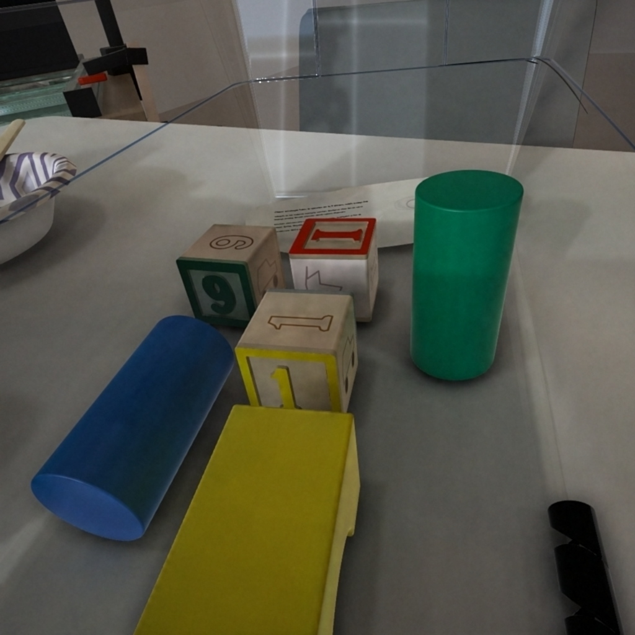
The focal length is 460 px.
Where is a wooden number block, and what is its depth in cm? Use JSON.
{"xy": [222, 267], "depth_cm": 17.0}
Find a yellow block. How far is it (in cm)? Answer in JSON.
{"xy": [261, 562], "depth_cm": 8.1}
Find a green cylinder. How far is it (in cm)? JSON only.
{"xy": [482, 219], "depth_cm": 11.6}
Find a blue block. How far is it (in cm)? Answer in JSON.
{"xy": [114, 439], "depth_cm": 11.0}
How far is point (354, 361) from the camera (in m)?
0.15
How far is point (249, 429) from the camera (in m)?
0.10
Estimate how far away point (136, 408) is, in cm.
11.7
